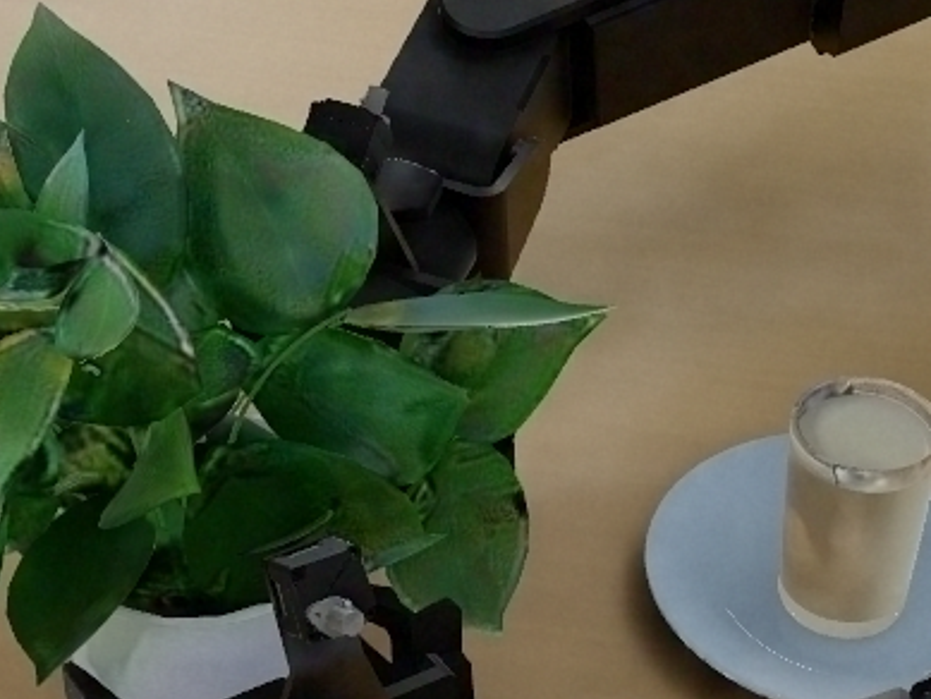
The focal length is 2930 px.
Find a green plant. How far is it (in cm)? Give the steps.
Pixel: (154, 233)
Opposite edges: (35, 673), (234, 108)
Span in pixels = √((234 − 35)² + (673 − 108)²) = 599 px
Real span ≈ 19.7 cm
Distance from the camera = focal length × real span / span in pixels = 2930 × 19.7 / 599 = 96.4 cm
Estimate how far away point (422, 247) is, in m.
1.096
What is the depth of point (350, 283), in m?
0.964
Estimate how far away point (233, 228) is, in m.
0.967
